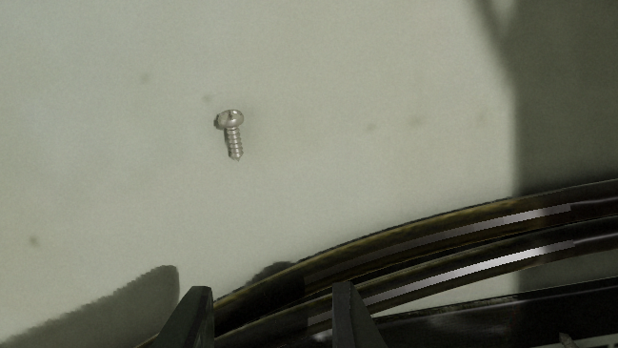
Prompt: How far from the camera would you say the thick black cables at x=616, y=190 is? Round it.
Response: 7 inches

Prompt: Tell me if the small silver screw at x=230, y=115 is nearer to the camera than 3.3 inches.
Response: no

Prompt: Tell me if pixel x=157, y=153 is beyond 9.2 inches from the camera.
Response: no

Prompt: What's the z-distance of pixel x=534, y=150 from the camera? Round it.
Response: 7 inches

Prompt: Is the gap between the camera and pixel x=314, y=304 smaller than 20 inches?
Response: yes

